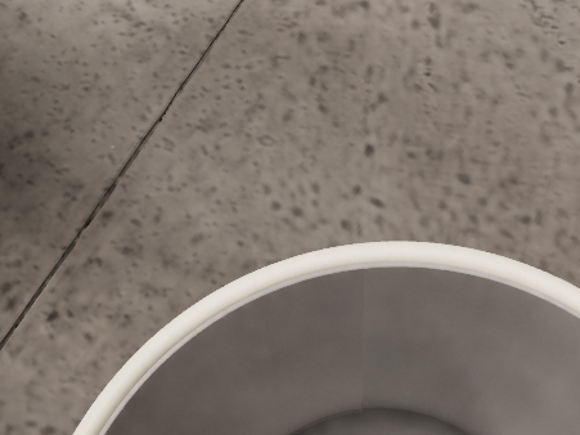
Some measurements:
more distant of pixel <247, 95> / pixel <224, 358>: pixel <247, 95>
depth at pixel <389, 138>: 22 centimetres
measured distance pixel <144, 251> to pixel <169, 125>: 4 centimetres
